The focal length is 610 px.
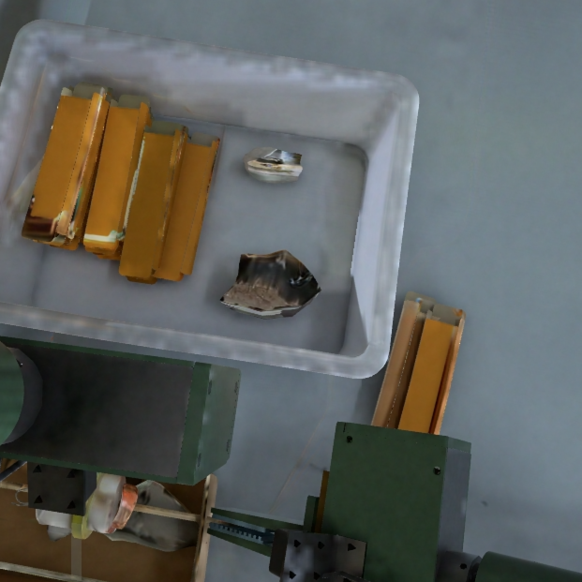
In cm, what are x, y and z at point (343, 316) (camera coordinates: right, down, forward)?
(4.4, 2.1, 51.8)

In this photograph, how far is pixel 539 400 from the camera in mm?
507

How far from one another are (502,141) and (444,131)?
54 millimetres

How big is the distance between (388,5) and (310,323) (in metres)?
0.326

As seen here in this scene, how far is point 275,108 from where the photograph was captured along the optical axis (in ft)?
1.713

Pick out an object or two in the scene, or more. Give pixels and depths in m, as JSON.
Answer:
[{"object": "dark brown rock", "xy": [265, 278], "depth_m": 0.462}, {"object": "long orange-brown channel", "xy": [438, 343], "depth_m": 0.476}, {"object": "pale narrow rods", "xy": [40, 572], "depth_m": 0.410}]

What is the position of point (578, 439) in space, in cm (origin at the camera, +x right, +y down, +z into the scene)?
(23.4, 12.1, 50.0)

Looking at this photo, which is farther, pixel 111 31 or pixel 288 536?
pixel 111 31

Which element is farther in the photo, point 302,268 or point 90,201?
point 90,201

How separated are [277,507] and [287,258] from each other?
196 millimetres

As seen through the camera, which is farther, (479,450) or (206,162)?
(206,162)

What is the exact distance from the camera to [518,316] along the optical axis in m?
0.524

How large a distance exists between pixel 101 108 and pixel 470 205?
330 mm

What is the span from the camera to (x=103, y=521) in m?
0.401

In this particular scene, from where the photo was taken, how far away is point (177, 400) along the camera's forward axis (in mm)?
217

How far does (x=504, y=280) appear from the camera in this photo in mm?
531

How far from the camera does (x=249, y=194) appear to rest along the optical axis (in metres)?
0.543

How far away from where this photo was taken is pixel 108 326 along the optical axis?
0.419 meters
